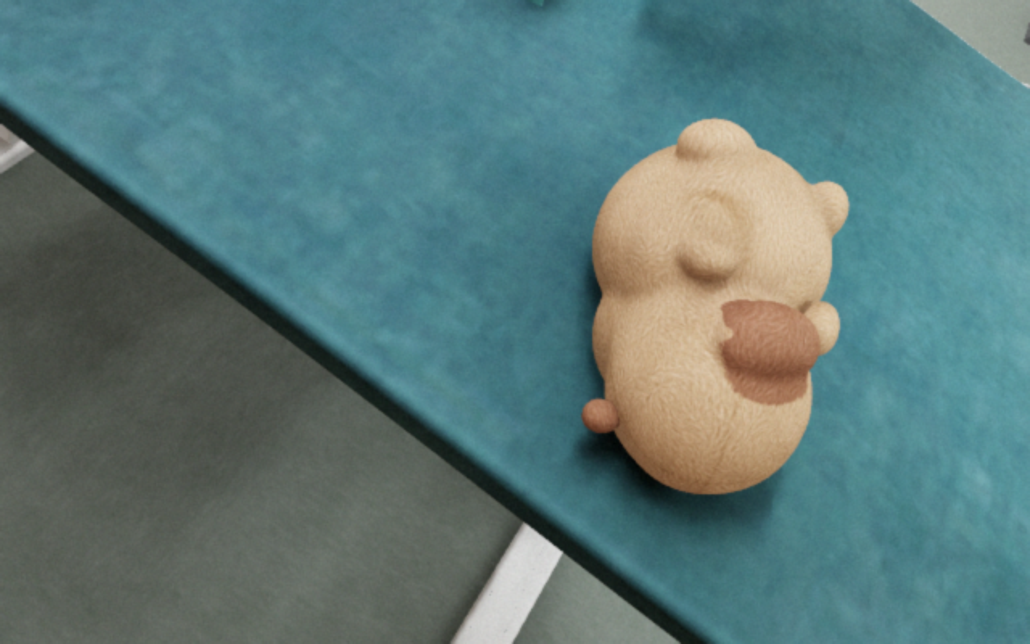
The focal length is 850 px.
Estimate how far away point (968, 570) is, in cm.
54.1
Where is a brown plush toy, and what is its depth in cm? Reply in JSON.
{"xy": [726, 375], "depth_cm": 42.8}
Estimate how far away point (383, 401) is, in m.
0.481
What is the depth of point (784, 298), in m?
0.475
